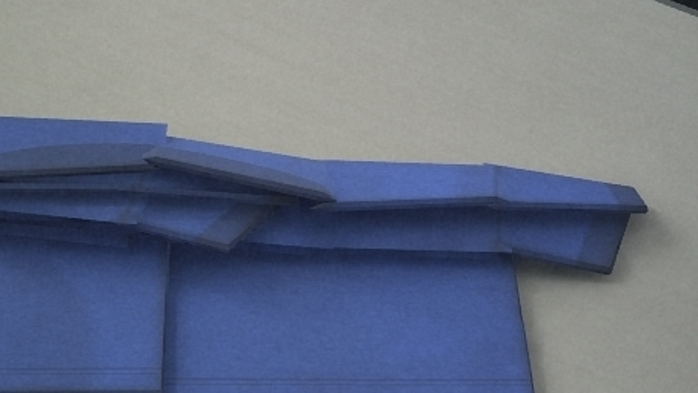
### Is the blue cloth @ (351, 320) at less than 2 feet from the camera? Answer yes or no.
No.

### Give me the depth of the point at (534, 163).
5.4 feet.

### I want to know how far the point at (36, 39) is from the camera.
5.8 feet.

### What's the depth of the point at (54, 212) in this frame?
5.0 feet.

### How far apart, point to point, are the blue cloth @ (351, 320) and the point at (426, 163)?
0.4 feet.

